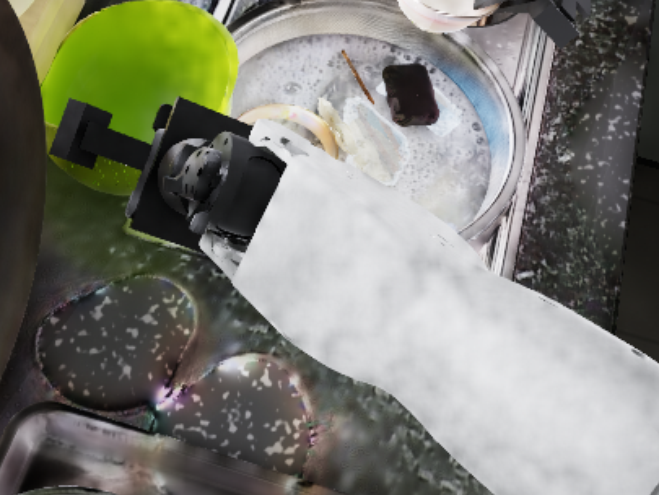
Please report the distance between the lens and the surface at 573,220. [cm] Roughly 114.5cm.
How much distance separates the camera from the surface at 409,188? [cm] Roughly 118.8cm.
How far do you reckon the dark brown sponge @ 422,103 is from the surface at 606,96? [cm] Roughly 20.0cm.
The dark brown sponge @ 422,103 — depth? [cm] Roughly 122.8cm.
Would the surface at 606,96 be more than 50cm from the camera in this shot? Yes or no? Yes.
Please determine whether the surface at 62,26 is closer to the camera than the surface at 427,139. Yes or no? Yes.
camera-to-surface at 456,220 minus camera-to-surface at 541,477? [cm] Roughly 62.2cm.
